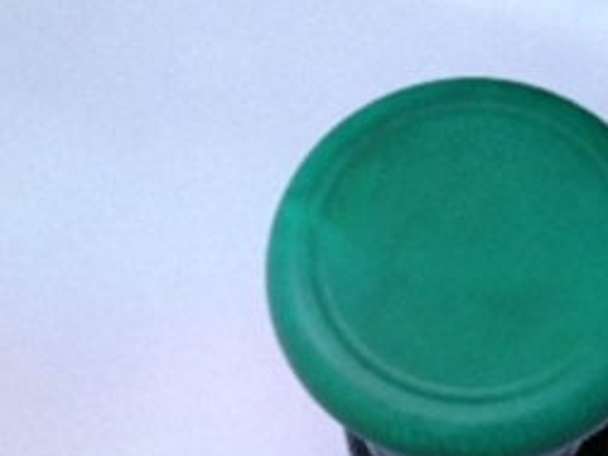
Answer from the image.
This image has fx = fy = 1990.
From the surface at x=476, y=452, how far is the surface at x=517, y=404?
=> About 0.2 inches apart.
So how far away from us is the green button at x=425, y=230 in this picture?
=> 7.0 inches or so.
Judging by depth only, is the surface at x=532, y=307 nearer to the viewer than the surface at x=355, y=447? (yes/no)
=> yes
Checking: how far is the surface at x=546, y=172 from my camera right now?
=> 7.1 inches or so.
